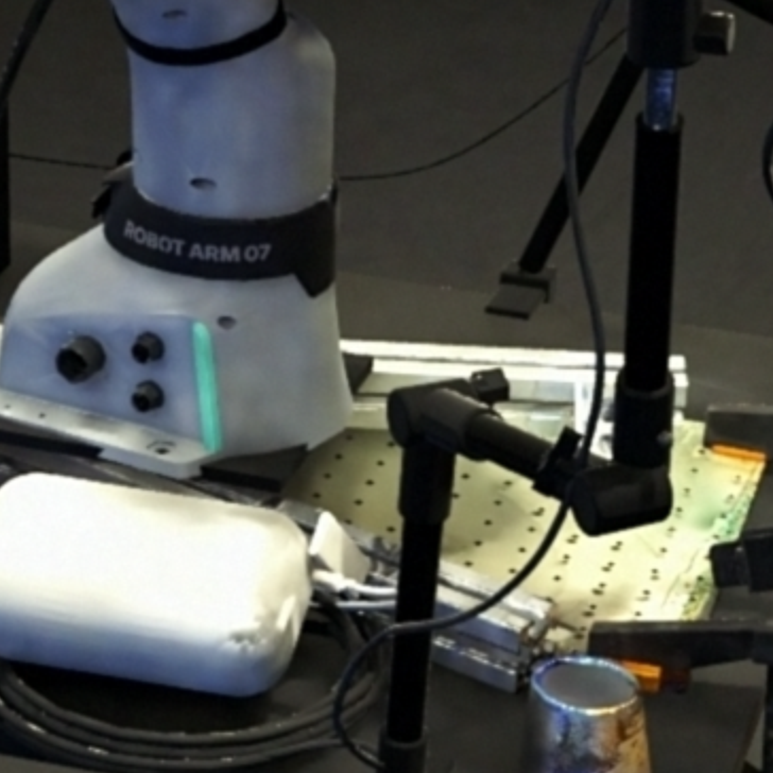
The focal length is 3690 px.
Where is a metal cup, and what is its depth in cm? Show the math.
Location: (572, 754)
Edges: (520, 748), (647, 748)
Size in pixels = 647 - 520 = 127 px
True size: about 6.4 cm
Depth = focal length * true size / size in pixels = 3690 * 6.4 / 127 = 186.0 cm
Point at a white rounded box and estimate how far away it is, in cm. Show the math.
Location: (190, 619)
Edges: (164, 683), (190, 496)
Size in pixels = sqrt((190 - 164)^2 + (683 - 496)^2) = 189 px
True size: about 9.7 cm
Depth = focal length * true size / size in pixels = 3690 * 9.7 / 189 = 189.4 cm
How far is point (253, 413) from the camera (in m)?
2.043
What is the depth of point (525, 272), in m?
2.381
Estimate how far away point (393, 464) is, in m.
2.156
